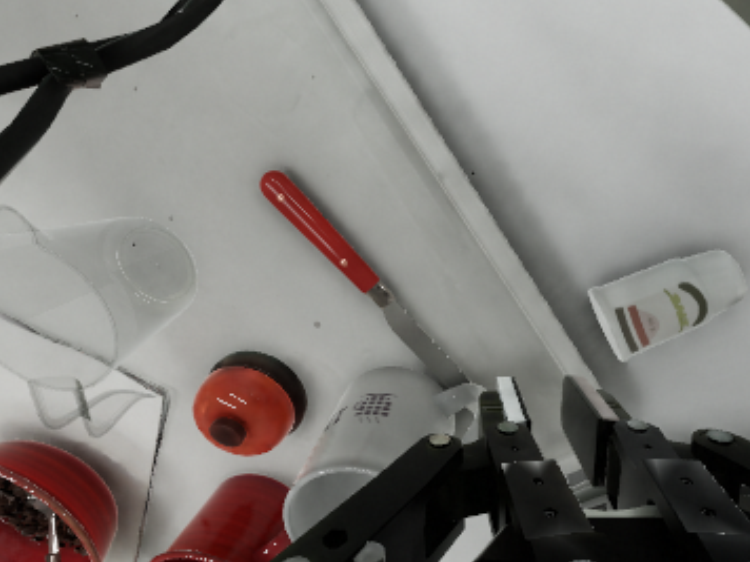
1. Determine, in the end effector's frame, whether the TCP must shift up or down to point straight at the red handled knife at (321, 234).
up
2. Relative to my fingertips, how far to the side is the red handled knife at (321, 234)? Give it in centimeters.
left by 10.6
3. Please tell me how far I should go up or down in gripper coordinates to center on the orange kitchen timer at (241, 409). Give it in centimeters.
down by 5.4
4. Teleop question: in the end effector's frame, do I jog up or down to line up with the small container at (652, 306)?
up
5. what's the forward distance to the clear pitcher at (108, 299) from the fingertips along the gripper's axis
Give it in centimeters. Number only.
4.7
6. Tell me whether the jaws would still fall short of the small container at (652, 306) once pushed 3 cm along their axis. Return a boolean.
True
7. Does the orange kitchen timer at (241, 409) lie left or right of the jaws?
left
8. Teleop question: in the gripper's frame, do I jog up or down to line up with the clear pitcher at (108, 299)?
up
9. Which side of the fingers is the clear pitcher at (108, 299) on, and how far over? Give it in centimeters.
left by 18.9
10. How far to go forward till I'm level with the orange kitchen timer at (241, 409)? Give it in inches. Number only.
4.2
